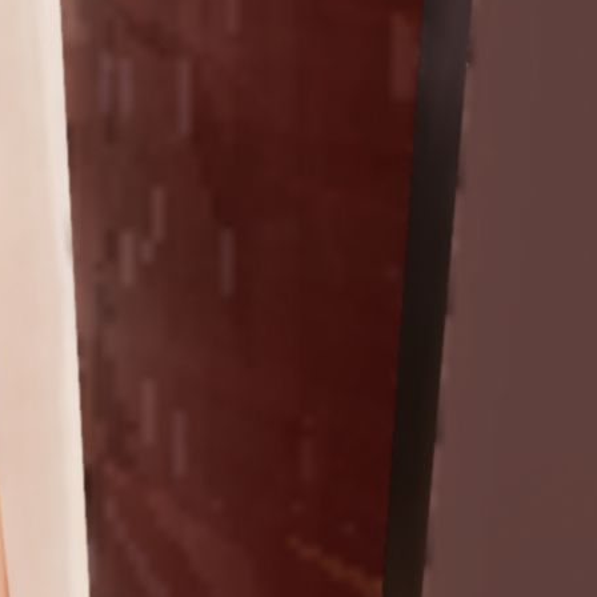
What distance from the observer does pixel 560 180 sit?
0.45m

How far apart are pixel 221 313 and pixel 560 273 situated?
246mm

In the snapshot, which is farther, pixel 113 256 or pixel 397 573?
pixel 113 256

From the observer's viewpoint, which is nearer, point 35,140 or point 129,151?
point 129,151

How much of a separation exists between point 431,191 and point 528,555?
1.181 ft

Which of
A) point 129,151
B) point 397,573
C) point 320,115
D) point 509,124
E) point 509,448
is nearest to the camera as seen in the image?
point 320,115

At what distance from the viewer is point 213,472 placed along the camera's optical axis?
0.29 meters

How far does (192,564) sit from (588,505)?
1.049ft

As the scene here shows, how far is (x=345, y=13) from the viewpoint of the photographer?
21.6 centimetres

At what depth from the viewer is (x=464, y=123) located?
1.278ft

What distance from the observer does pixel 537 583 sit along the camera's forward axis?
548mm

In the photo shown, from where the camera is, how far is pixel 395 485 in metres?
0.24

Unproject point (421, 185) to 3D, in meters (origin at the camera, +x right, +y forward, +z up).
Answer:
(0.026, 0.217, 0.024)

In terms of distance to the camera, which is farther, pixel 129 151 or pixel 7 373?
pixel 7 373

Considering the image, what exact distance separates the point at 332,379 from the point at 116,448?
115mm

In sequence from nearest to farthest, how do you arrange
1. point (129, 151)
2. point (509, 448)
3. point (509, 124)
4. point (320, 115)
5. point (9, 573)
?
point (320, 115)
point (129, 151)
point (9, 573)
point (509, 124)
point (509, 448)

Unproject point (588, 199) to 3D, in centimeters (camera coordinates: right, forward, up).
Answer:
(13.4, 47.3, 4.6)

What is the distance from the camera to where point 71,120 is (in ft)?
1.01

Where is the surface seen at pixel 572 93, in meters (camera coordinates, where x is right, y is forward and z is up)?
(0.118, 0.438, 0.088)

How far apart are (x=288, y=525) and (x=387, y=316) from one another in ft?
0.25

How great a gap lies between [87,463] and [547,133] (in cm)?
23.4

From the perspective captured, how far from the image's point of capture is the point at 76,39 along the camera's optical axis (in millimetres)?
296

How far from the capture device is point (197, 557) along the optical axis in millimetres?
311
